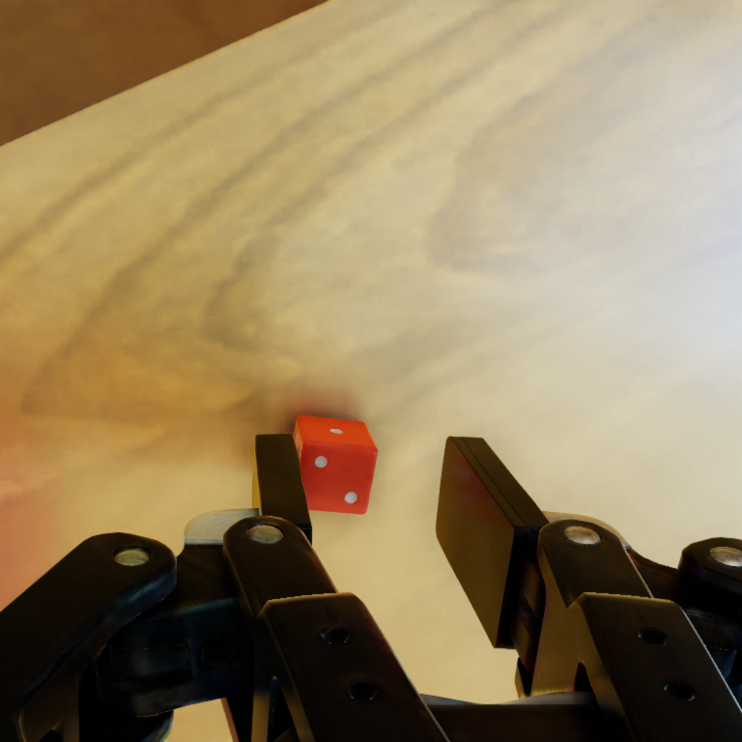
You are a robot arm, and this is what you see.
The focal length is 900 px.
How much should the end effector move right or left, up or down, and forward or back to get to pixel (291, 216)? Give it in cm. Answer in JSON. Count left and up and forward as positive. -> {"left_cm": 1.2, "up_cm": 4.7, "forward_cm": 2.1}
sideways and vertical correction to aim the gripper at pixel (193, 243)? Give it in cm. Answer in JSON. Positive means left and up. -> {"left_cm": 3.2, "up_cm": 4.2}
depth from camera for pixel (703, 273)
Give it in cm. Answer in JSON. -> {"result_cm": 18.5}
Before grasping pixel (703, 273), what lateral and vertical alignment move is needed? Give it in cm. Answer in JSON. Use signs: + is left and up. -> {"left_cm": -7.3, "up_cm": 3.5}
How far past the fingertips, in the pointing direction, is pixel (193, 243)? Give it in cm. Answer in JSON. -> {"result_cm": 2.1}
